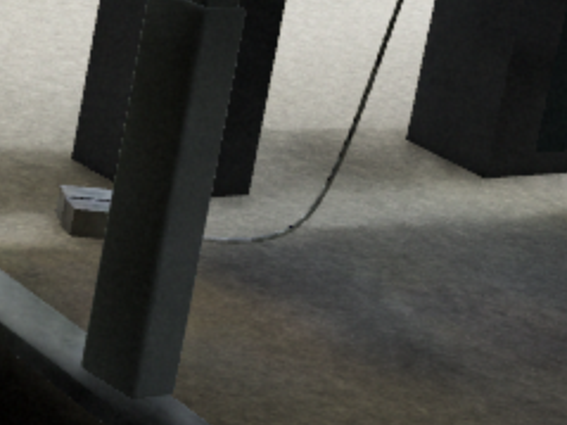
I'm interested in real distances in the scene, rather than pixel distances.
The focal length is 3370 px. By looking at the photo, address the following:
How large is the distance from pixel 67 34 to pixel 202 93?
4.401 ft

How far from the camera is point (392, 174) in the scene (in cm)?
387.2

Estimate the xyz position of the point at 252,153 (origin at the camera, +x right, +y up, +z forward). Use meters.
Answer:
(-0.033, 0.064, 3.665)

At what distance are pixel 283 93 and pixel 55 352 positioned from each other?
114.4cm

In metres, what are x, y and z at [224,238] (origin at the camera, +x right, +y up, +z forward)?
(-0.061, -0.027, 3.462)

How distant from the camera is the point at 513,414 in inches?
125.13

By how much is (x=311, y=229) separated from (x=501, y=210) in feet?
0.97

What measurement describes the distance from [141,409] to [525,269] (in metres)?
0.80

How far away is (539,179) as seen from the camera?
396.9 centimetres

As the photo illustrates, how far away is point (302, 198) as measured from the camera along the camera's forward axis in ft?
12.19

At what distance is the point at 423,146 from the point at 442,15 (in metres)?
0.16

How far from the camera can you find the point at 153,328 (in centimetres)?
293.2

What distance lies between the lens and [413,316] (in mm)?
3398

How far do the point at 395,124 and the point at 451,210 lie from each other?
0.32 metres

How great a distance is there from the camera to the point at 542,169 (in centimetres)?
397.8

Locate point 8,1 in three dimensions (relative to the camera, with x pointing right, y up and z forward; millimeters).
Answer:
(-350, 268, 4297)

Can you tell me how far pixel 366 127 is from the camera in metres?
4.04

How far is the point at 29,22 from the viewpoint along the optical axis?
421.6 cm
